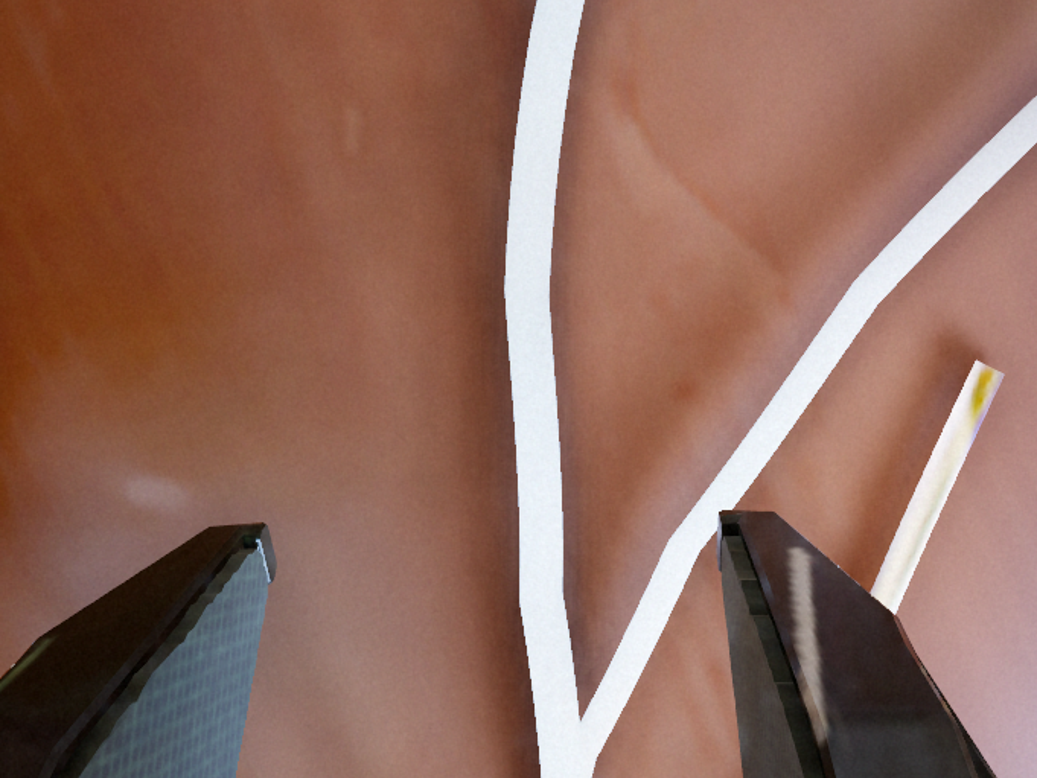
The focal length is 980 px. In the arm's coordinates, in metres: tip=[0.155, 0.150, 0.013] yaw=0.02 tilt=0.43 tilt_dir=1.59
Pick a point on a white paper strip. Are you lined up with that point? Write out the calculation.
White paper strip: pixel (535, 360)
Where the gripper would land: (523, 451)
Error right in the picture: about 0.001 m
Error up in the picture: about 0.011 m
Picture right, in the arm's axes = (cos(yaw), sin(yaw)) = (cos(0.02), sin(0.02)) = (1.000, 0.020)
Picture up, in the arm's axes = (-sin(yaw), cos(yaw)) = (-0.020, 1.000)
Move = error right * picture right + error up * picture up = 0.001 * (1.000, 0.020) + 0.011 * (-0.020, 1.000) = (0.001, 0.011) m
New position = tip + move = (0.155, 0.150) + (0.001, 0.011) = (0.156, 0.161) m
Length of the move = sqrt(0.001^2 + 0.011^2) = 0.011 m
Lined up (within 0.02 m)? 0.011 < 0.02, so yes
